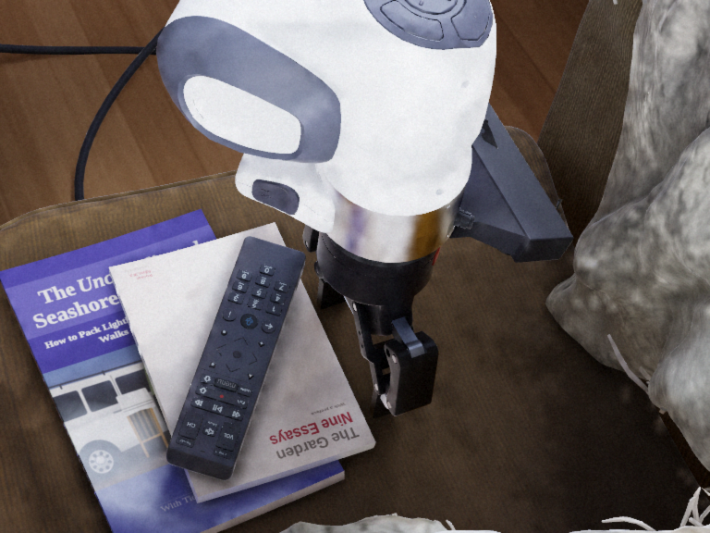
spatial distance the spot at <42, 87> to the blue book located at <98, 354> ... 90cm
the black remote control located at <208, 405> camera range ... 94cm
the blue book located at <98, 354> range from camera ... 98cm
